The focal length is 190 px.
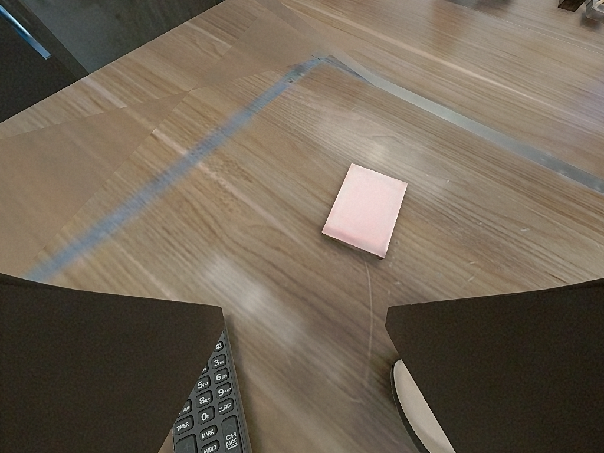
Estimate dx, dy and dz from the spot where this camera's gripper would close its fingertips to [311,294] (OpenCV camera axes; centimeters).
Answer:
(0.7, 1.7, 7.9)

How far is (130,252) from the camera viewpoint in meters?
0.179

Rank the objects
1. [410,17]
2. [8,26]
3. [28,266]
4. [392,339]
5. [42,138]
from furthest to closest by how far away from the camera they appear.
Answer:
[8,26] → [410,17] → [42,138] → [28,266] → [392,339]

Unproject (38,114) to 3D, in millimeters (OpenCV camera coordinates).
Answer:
(-323, -137, 238)

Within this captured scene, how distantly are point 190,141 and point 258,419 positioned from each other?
0.270m

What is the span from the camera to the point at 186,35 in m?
0.301

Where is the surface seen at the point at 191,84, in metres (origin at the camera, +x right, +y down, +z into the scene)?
(-0.148, -0.191, 0.261)

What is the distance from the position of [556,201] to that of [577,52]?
299 mm

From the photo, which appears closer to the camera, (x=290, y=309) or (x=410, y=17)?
(x=290, y=309)

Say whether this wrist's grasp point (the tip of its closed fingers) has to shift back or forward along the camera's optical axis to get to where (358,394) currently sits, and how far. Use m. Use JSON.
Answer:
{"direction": "forward", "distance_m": 0.055}

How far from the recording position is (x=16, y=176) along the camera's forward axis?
20.7 cm

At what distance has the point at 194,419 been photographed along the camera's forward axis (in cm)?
12.5

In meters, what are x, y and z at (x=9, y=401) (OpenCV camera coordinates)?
(-0.039, 0.023, 0.026)

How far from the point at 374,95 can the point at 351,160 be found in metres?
0.115

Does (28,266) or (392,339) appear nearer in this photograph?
(392,339)

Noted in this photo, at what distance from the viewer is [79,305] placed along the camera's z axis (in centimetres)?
3.3

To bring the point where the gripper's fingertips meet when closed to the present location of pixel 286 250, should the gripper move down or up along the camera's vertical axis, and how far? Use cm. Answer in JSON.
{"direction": "up", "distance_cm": 1.9}

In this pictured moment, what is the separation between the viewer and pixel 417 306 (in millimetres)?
66

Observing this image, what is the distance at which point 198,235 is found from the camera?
0.610ft

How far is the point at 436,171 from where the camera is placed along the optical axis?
21.6 cm

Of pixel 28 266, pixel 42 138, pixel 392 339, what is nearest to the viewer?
pixel 392 339

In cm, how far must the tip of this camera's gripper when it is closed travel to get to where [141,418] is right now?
5.9

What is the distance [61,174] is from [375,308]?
13.63 inches

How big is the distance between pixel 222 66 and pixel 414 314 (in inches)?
14.27

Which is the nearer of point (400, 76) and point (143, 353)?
point (143, 353)

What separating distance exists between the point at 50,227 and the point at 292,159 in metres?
0.246

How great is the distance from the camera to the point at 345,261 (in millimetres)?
179
